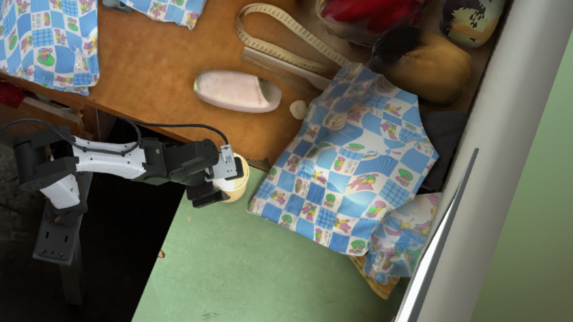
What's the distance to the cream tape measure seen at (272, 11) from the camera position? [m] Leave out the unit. 4.15
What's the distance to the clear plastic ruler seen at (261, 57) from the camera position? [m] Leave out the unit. 4.12
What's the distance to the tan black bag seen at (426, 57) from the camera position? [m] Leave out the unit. 4.03
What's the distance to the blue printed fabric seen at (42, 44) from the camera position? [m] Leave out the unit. 4.01
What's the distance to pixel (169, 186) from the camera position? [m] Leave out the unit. 4.78
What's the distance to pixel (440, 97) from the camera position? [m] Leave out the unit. 4.03
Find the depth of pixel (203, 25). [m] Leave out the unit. 4.14
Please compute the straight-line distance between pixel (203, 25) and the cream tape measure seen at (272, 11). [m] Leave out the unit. 0.15
